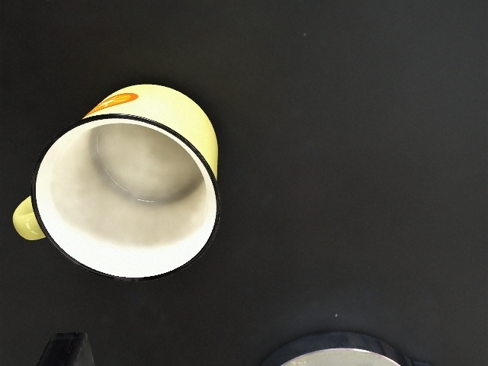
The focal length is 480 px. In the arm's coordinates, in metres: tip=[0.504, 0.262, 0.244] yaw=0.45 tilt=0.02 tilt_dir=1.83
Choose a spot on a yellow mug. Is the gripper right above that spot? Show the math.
Yellow mug: at (136, 170)
Spot straight below the gripper: (260, 94)
Error right in the picture ≈ -0.082 m
Error up in the picture ≈ -0.049 m
Picture right, in the arm's axes = (cos(yaw), sin(yaw)) = (cos(0.45), sin(0.45)) = (0.900, 0.435)
Picture up, in the arm's axes = (-sin(yaw), cos(yaw)) = (-0.435, 0.900)
Move = error right · picture right + error up · picture up = -0.082 · (0.900, 0.435) + (-0.049) · (-0.435, 0.900) = (-0.052, -0.080) m
New position = tip + move = (0.504, 0.262) + (-0.052, -0.080) = (0.452, 0.182) m
Distance to move = √((-0.052)² + (-0.080)²) = 0.095 m
Lined up (within 0.02 m)? 0.095 ≥ 0.02, so no
